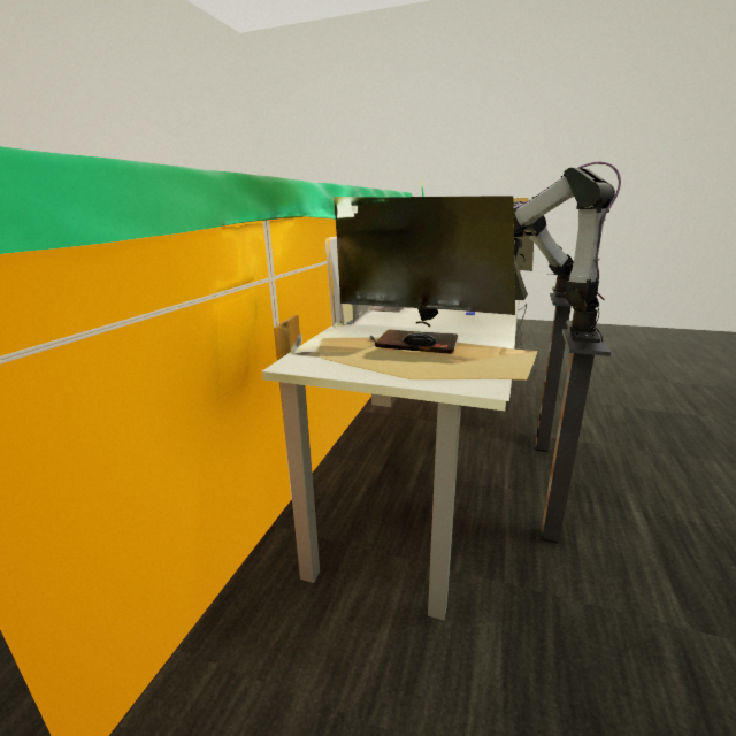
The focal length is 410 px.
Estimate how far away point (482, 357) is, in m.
1.127
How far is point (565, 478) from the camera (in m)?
1.377
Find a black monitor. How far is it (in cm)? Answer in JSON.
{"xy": [432, 248], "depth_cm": 112.9}
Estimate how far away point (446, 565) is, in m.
1.132
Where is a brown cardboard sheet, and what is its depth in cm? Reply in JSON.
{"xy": [362, 353], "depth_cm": 117.0}
